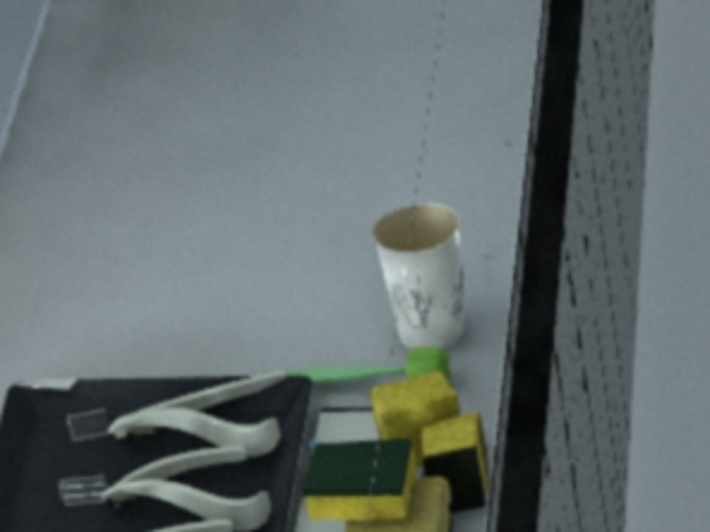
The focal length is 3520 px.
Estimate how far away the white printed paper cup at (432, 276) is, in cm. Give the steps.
Real size: about 7.5 cm
Edges: (386, 278), (462, 275)
Size in pixels = sqrt((462 - 386)^2 + (278 - 275)^2) = 76 px
Depth = focal length * real size / size in pixels = 3520 * 7.5 / 76 = 347.4 cm
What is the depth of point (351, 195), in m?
3.713
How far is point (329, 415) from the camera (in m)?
3.389
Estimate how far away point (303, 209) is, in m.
3.709
